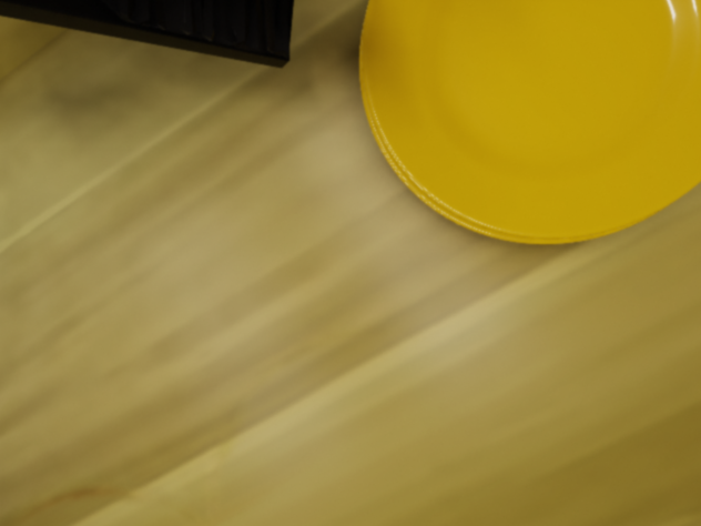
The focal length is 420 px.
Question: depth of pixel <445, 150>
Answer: Pixel <445, 150> sits about 16.6cm away.

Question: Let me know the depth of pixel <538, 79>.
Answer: Somewhere near 16.4cm.

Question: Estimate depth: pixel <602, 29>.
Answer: Pixel <602, 29> sits about 16.0cm away.

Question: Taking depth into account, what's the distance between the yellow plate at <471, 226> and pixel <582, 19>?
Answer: Estimated: 9.0cm.

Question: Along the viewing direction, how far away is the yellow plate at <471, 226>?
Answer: 16.5cm from the camera.

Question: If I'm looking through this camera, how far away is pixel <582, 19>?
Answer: It's 16.0cm away.

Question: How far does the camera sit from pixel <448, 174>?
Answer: The depth is 16.5cm.

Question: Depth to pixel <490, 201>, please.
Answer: About 16.3cm.

